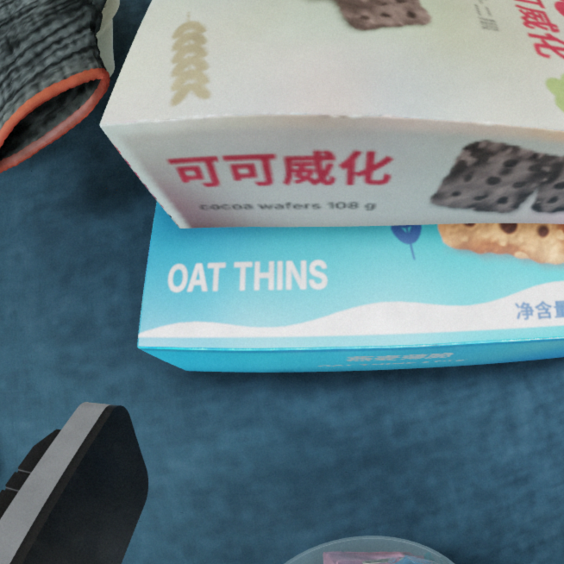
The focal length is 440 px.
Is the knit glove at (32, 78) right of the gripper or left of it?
left
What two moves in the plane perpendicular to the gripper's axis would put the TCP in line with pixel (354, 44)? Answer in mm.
left 3 millimetres / up 71 millimetres
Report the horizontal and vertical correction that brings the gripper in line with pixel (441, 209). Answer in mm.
right 23 millimetres / up 26 millimetres
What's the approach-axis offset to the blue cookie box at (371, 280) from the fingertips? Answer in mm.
59 millimetres
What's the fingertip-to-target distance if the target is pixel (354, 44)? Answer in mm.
90 millimetres
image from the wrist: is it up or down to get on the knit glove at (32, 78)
up
